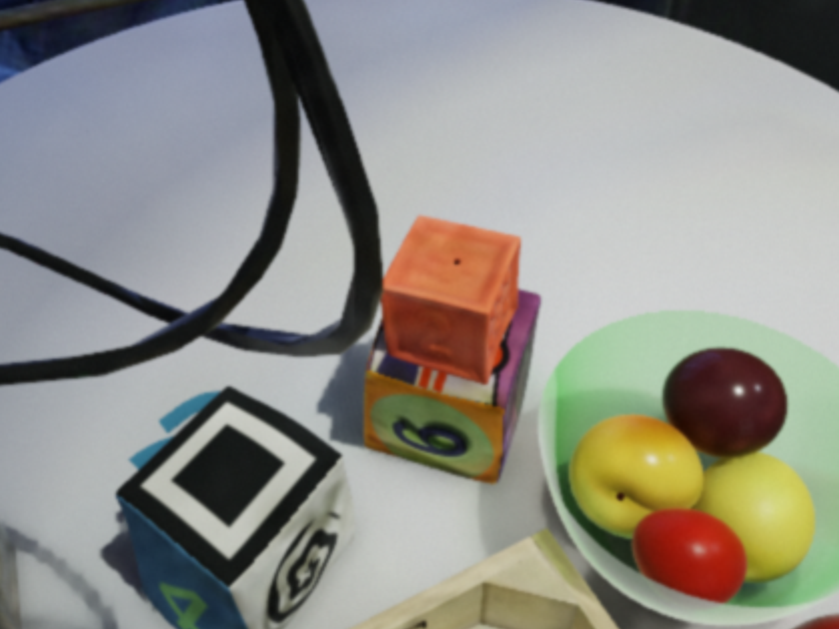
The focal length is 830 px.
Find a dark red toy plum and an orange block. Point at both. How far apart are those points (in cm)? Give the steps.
Dark red toy plum: at (711, 417), depth ≈ 38.5 cm
Orange block: at (451, 285), depth ≈ 38.8 cm
Difference in the image plane ≈ 13.5 cm
Depth difference = 38.8 − 38.5 = 0.3 cm
Distance = √(difference in the image plane² + depth difference²) = √(13.5² + 0.3²) = 13.5 cm
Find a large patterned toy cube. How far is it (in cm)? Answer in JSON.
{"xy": [267, 505], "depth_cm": 37.2}
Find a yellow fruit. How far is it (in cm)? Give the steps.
Pixel: (635, 455)
Opposite edges: (576, 500), (688, 442)
Span in pixels = √((688 − 576)² + (500 − 442)²) = 126 px
True span ≈ 6.0 cm
Depth = focal length × true span ÷ span in pixels = 830 × 6.0 ÷ 126 = 39.5 cm
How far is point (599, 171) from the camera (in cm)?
62.5
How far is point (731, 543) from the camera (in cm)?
35.2
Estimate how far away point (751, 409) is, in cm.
38.0
